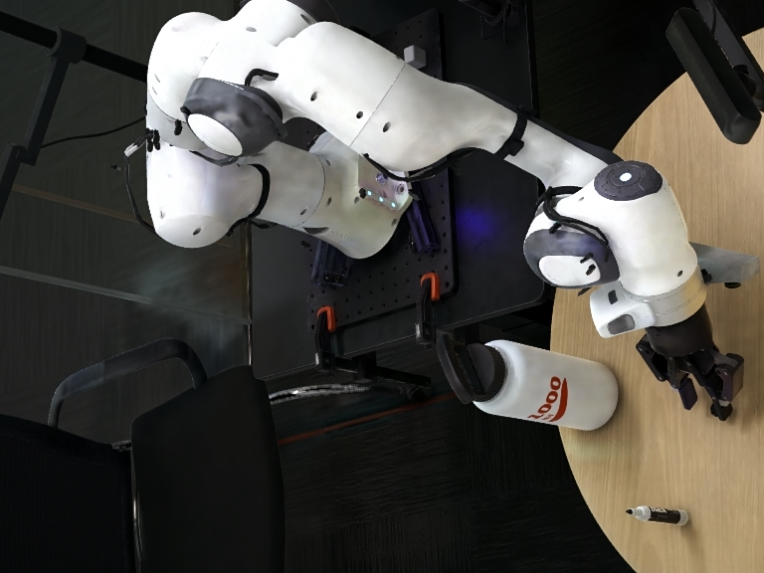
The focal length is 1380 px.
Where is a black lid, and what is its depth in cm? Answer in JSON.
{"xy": [485, 364], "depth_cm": 162.7}
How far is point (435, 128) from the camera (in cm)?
146.4
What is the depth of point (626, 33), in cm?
278.5
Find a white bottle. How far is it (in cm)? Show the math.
Pixel: (540, 392)
Edge pixels: (540, 422), (555, 352)
Size in the image = √((555 - 540)² + (422 - 352)²) = 72 px
Actual size ≈ 8.9 cm
Distance from the camera = focal length × actual size / size in the image = 1380 × 8.9 / 72 = 170.6 cm
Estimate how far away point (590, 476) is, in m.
1.794
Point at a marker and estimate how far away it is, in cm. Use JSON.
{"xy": [639, 512], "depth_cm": 161.7}
